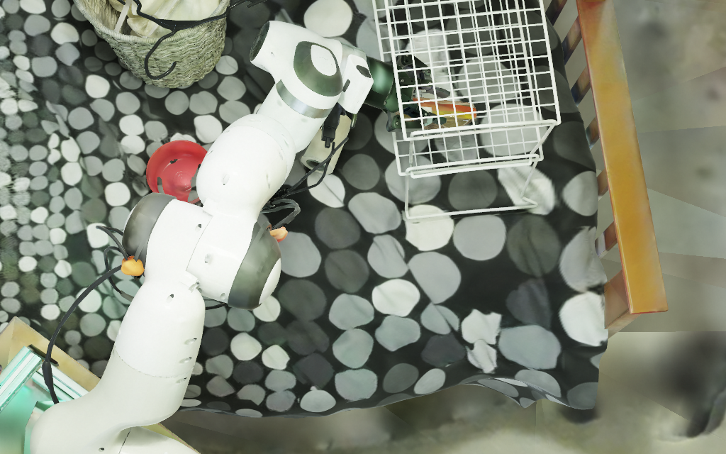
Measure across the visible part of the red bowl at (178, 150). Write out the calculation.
Actual size ≈ 8.9 cm
Opposite edges: (147, 165), (194, 173)
Apparent size = sqrt((194 - 147)^2 + (173 - 165)^2) = 48 px
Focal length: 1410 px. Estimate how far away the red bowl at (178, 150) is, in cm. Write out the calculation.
Distance = focal length * actual size / apparent size = 1410 * 8.9 / 48 = 261.4 cm
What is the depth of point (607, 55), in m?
2.50
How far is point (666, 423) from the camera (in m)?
3.29
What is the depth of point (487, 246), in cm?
253.7
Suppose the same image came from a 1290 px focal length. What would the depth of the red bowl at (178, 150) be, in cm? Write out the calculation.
Distance = focal length * actual size / apparent size = 1290 * 8.9 / 48 = 239.2 cm
